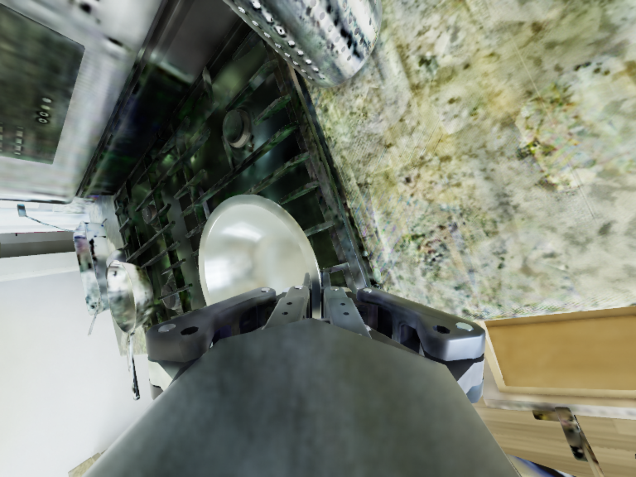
Please report the distance between the lens and the stove grate near (348, 257).
=> around 27.4 cm
How far is the spot at (431, 168) from me, looking through this camera?
=> around 23.7 cm
What's the distance from my viewpoint to the burner cap near (232, 122)?
=> around 39.4 cm
I want to know how far the stove grate near (348, 257) is from the spot at (142, 243).
=> around 61.9 cm
How far into the scene is the silver pan near (139, 292), counting from the camera?
=> around 52.5 cm
